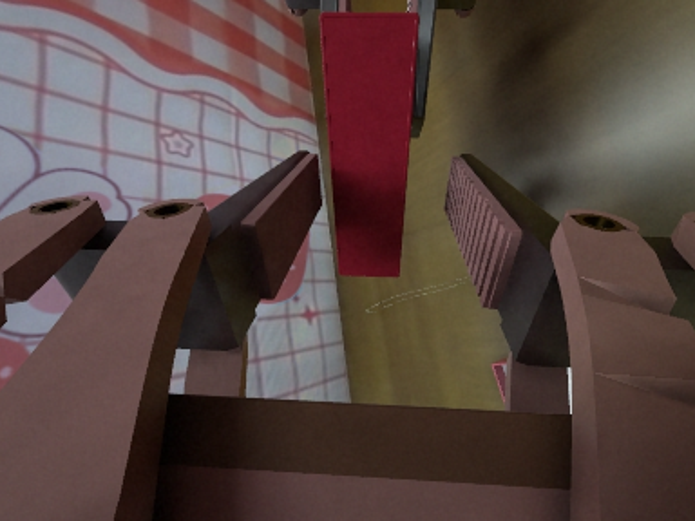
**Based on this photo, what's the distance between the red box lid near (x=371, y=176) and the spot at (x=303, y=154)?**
about 1.0 in

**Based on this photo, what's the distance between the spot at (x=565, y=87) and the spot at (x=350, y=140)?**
about 7.7 in

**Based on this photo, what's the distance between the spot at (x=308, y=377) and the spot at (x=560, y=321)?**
about 12.8 in

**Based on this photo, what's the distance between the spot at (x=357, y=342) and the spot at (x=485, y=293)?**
about 12.3 in

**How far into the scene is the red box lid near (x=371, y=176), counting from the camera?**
about 3.6 in

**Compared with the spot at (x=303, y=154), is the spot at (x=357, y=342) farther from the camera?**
yes

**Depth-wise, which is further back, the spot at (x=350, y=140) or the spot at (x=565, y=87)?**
the spot at (x=565, y=87)

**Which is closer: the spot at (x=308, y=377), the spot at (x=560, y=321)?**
the spot at (x=560, y=321)

